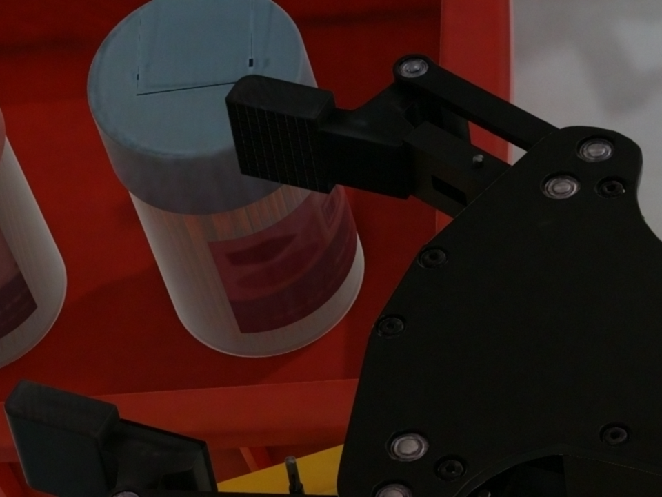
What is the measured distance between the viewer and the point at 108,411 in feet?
1.536

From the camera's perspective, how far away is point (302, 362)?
70.9 centimetres

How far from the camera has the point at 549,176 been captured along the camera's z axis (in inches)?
19.26

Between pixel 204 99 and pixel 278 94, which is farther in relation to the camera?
pixel 204 99

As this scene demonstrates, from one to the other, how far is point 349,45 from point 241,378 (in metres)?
0.103

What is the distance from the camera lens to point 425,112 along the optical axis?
52.1 cm

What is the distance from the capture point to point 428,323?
1.536 ft

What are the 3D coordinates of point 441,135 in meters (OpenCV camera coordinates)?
(0.019, -0.019, 0.508)

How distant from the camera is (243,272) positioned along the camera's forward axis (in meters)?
0.682

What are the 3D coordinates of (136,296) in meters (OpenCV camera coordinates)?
(-0.048, 0.012, 0.730)

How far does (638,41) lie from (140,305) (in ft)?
0.471

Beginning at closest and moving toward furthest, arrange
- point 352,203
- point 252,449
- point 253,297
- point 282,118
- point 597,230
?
1. point 597,230
2. point 282,118
3. point 252,449
4. point 253,297
5. point 352,203

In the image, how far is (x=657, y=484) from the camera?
444mm

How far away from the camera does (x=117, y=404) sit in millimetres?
627

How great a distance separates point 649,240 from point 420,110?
61 mm

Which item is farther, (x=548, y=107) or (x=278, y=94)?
(x=548, y=107)

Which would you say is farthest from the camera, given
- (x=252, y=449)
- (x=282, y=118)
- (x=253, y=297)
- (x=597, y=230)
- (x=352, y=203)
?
(x=352, y=203)

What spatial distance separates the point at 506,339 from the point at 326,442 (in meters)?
0.180

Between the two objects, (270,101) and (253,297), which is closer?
(270,101)

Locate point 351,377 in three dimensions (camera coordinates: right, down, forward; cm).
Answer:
(0.5, 3.1, 70.3)

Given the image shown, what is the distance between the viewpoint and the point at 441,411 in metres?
0.454

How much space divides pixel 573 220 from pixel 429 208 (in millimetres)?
249
